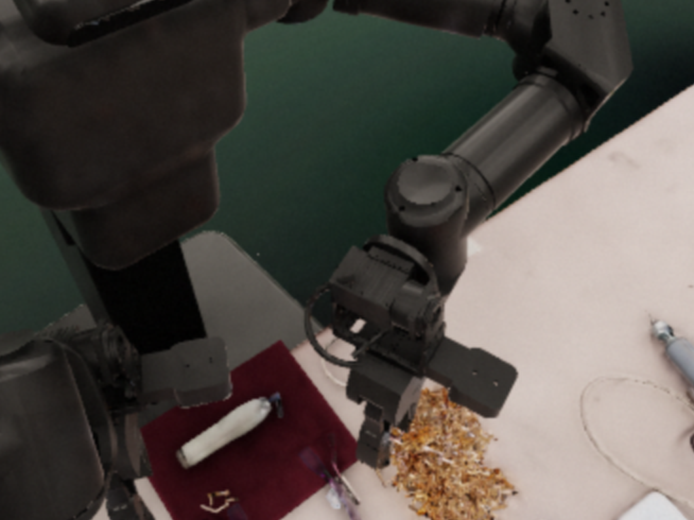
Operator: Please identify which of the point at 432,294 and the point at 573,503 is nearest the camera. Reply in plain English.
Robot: Out of the point at 432,294 and the point at 573,503, closest to the camera is the point at 432,294.
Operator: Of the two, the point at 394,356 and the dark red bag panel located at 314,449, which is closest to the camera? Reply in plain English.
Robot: Between the point at 394,356 and the dark red bag panel located at 314,449, the one more in the foreground is the point at 394,356.
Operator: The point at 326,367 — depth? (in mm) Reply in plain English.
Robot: The point at 326,367 lies at roughly 931 millimeters from the camera.
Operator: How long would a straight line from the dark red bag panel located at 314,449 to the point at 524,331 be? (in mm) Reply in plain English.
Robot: The distance of the dark red bag panel located at 314,449 from the point at 524,331 is about 323 millimeters.
